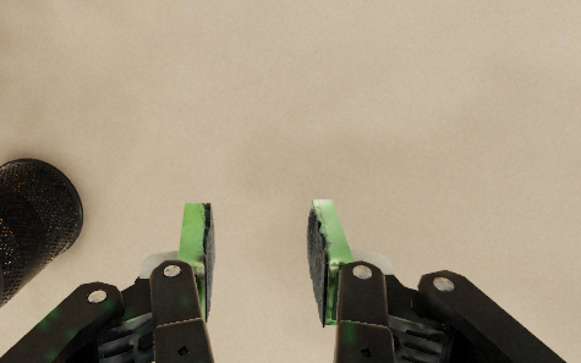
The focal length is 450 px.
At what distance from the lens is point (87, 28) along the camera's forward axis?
29.0cm

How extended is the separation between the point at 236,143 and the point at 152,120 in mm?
63

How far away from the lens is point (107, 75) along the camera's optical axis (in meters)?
0.302

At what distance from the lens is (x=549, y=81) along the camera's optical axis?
28.5 centimetres

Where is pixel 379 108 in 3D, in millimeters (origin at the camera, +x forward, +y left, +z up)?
(298, -56, 51)

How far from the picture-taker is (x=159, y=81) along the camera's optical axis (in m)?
0.301

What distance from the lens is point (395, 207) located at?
32.2 centimetres

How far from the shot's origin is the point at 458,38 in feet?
0.915

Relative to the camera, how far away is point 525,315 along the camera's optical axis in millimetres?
344

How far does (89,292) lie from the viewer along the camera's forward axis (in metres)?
0.117

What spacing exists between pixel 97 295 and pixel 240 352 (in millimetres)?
279

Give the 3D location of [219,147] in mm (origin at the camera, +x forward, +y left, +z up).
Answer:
(315, 52, 27)

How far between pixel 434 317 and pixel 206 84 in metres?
0.223

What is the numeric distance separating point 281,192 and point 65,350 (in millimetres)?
228
